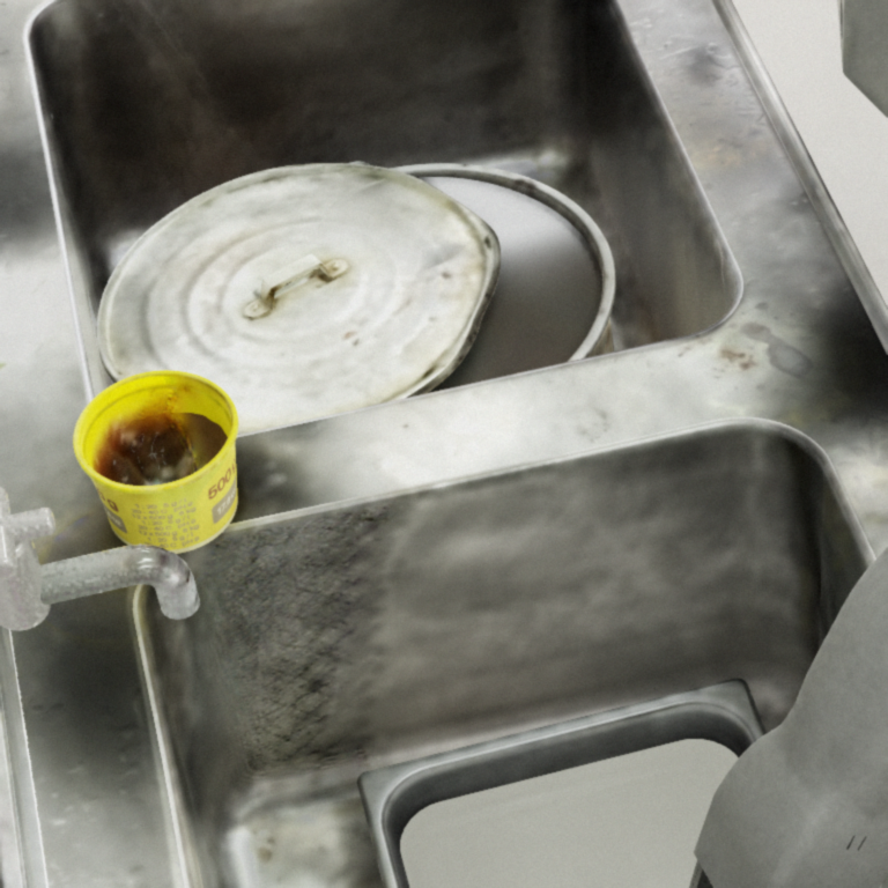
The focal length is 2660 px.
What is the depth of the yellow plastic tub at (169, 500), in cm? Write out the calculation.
Physical size ≈ 11.5 cm
Edges: (77, 459), (235, 463)
Size in pixels = √((235 - 77)² + (463 - 459)²) = 158 px
Depth = focal length · physical size / size in pixels = 2660 · 11.5 / 158 = 193.6 cm
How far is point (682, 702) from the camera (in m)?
2.141
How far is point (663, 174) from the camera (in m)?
2.331
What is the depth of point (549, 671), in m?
2.170
